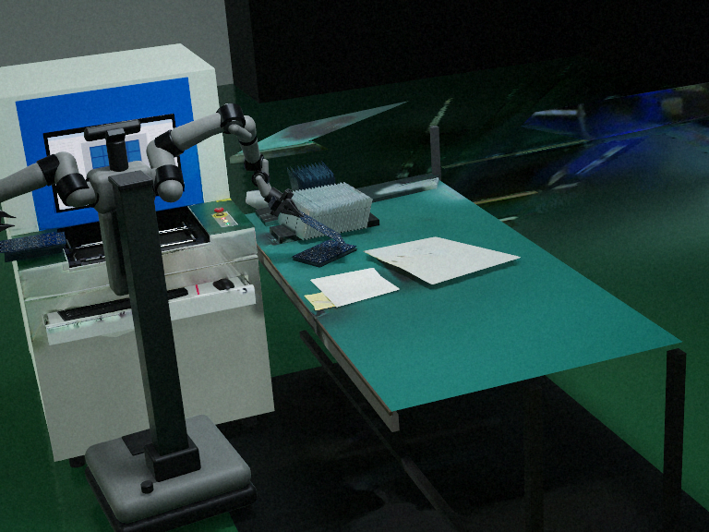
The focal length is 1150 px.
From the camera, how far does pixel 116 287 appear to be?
3724 mm

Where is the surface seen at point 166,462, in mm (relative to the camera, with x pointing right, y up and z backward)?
(-624, -652, -3819)

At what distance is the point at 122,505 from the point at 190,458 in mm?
272

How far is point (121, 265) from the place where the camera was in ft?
12.087

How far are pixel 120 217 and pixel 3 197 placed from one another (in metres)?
0.380

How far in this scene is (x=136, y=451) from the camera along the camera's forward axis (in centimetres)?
402.1

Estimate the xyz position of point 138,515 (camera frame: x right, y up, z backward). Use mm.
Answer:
(-707, -816, -3754)

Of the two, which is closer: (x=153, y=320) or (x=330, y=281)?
(x=153, y=320)

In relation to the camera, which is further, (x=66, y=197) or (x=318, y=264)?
(x=318, y=264)

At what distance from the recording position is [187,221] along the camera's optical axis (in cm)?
451.1

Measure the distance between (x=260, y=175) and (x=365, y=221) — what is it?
1.734 ft

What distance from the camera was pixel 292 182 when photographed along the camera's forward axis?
4645mm

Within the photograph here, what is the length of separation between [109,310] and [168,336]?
0.457 m

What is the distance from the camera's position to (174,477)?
3850 mm

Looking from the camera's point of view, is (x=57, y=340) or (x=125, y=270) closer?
(x=125, y=270)

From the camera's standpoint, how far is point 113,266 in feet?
12.130

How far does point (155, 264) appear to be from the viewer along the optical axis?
360.7cm
